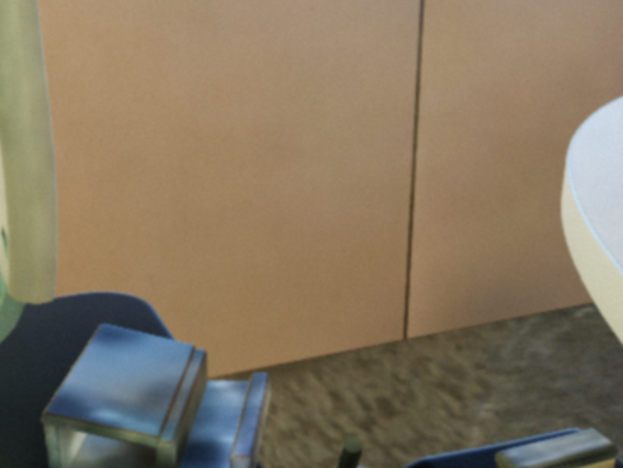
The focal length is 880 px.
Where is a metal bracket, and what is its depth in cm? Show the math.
Location: (138, 408)
Endpoints: (45, 407), (267, 410)
Apparent span = sqrt((267 - 45)^2 + (410 - 407)^2) = 222 px
Actual span: about 4.9 cm
Depth = focal length * actual span / apparent span = 880 * 4.9 / 222 = 19.4 cm
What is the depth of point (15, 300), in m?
0.123
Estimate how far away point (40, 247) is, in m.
0.116
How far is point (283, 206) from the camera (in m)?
1.630
